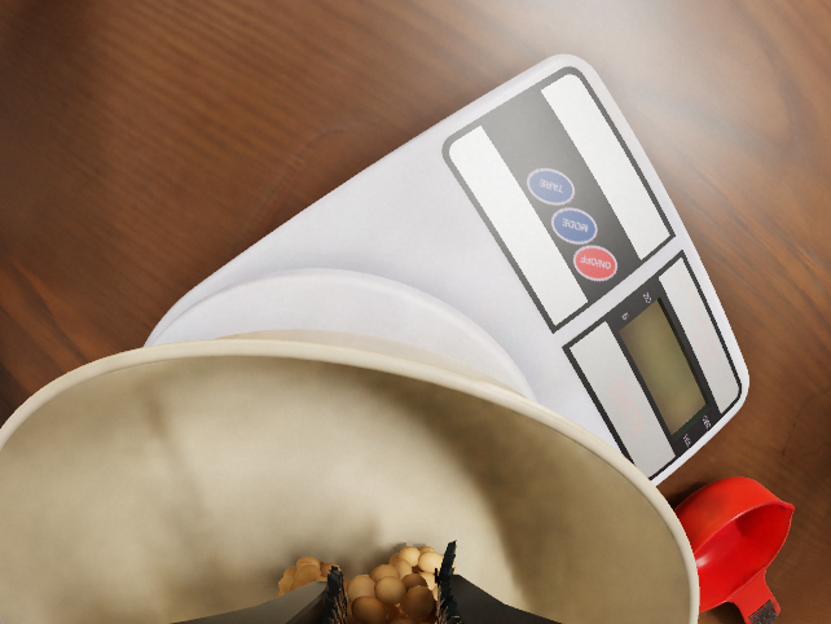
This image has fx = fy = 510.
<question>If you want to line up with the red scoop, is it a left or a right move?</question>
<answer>right</answer>
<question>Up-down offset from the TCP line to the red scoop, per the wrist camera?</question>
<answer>down by 6.6 cm</answer>
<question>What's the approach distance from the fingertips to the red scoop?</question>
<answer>approximately 8.5 cm</answer>
